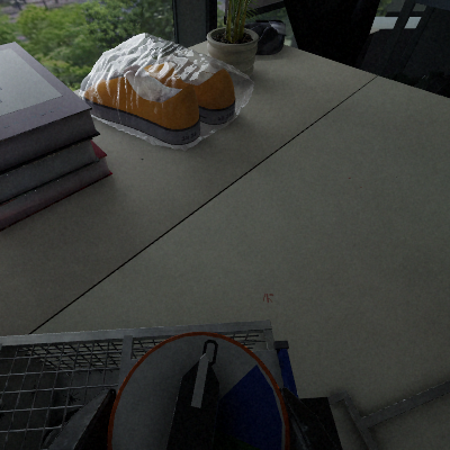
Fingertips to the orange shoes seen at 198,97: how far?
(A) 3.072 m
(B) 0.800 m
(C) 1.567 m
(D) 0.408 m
D
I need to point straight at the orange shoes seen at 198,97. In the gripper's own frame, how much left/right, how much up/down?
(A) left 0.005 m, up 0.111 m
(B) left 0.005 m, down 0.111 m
A
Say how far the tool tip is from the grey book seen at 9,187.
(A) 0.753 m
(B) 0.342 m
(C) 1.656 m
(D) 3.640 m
B
